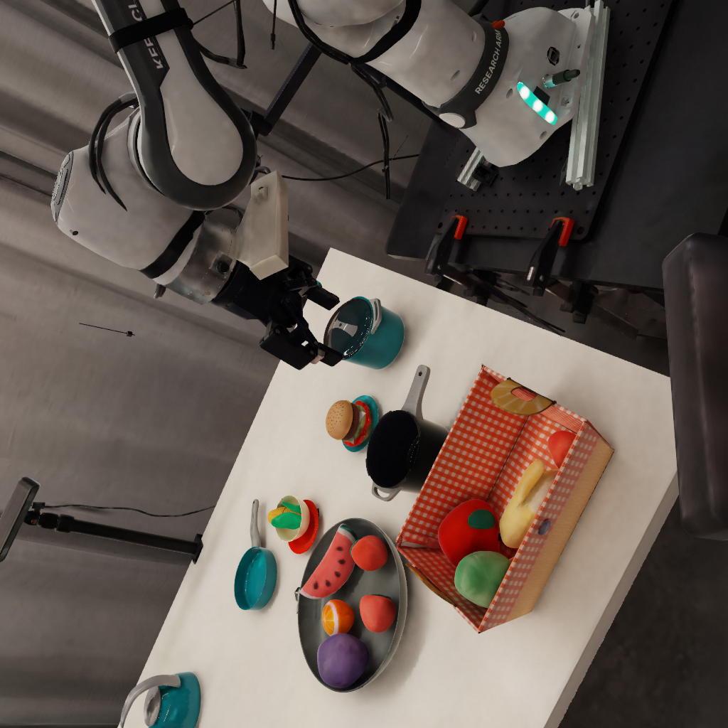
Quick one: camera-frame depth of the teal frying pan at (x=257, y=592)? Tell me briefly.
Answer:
Around 128.1 centimeters.
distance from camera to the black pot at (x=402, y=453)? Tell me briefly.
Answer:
Close to 105.8 centimeters.
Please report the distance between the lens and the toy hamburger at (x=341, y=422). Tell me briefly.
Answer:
Roughly 112.4 centimeters.
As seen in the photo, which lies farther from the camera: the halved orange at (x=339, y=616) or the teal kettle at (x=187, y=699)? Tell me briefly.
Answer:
The teal kettle lies farther out.
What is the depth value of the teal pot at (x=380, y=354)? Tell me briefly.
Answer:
Somewhere near 113.7 centimeters.
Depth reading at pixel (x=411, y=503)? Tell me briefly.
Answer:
Pixel (x=411, y=503) sits about 103.0 centimeters away.
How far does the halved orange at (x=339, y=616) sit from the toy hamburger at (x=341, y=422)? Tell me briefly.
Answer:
About 29.9 centimeters, straight-line.
